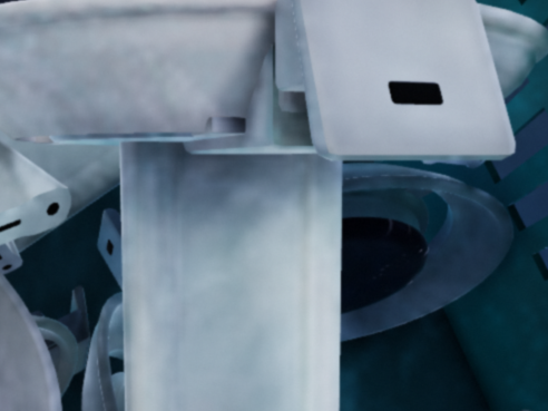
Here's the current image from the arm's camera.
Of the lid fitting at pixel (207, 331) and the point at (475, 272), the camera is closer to the lid fitting at pixel (207, 331).
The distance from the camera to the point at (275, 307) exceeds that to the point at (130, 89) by 5.7 centimetres.
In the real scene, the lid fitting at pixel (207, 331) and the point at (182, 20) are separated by 8.1 centimetres, point to point.
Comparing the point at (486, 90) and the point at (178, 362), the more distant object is the point at (178, 362).
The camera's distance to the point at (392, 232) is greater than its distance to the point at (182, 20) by 13.1 centimetres.
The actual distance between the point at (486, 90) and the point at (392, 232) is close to 13.9 centimetres.
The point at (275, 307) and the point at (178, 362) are 2.6 centimetres apart.
